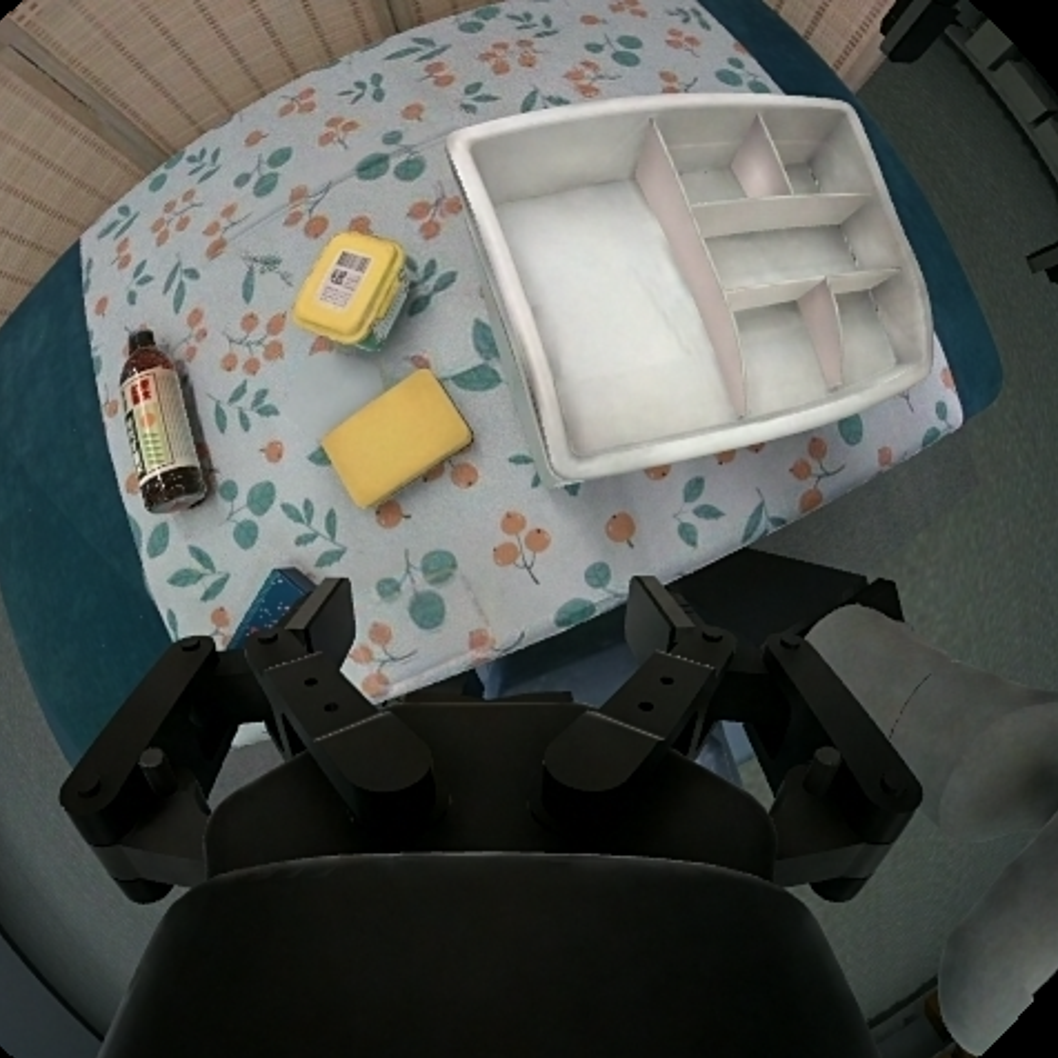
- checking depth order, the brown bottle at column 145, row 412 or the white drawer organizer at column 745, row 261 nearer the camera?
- The white drawer organizer is closest.
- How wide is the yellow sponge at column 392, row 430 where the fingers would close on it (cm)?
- Something like 7.5cm.
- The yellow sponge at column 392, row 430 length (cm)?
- About 11.1cm, I think.
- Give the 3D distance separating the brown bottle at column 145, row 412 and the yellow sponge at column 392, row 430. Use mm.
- About 245mm, straight-line.
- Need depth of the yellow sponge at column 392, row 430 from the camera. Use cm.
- Close to 38.3cm.
